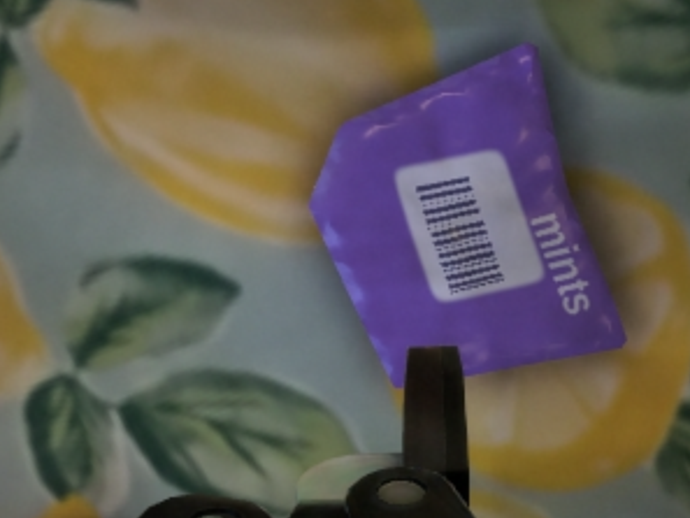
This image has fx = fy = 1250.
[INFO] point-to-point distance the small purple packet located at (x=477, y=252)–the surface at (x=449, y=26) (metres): 0.05
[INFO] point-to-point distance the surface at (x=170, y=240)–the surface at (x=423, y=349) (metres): 0.12
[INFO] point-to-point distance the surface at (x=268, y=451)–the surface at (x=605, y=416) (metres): 0.08
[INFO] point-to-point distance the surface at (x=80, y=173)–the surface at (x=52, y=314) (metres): 0.03
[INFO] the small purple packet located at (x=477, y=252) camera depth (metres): 0.26
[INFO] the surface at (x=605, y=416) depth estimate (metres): 0.28
